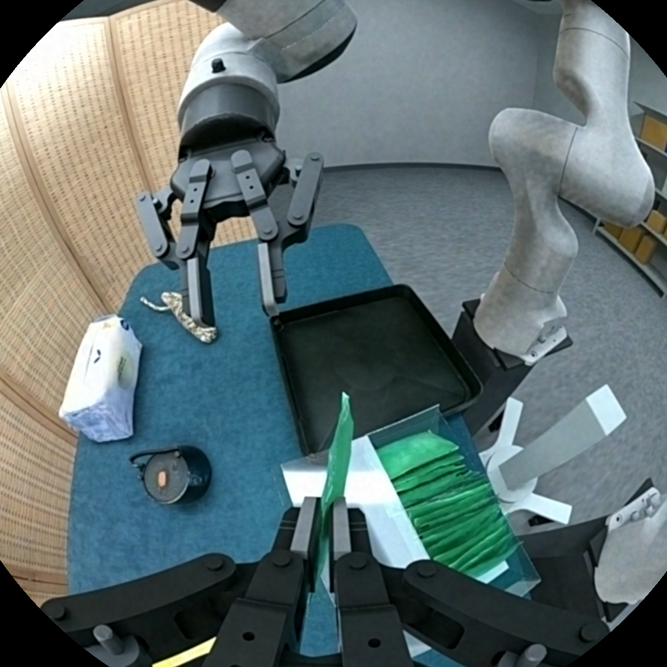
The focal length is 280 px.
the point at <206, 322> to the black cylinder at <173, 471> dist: 282mm.
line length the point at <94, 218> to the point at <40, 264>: 307mm.
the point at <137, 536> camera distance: 268mm.
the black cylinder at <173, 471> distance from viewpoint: 301mm.
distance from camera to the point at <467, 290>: 1632mm.
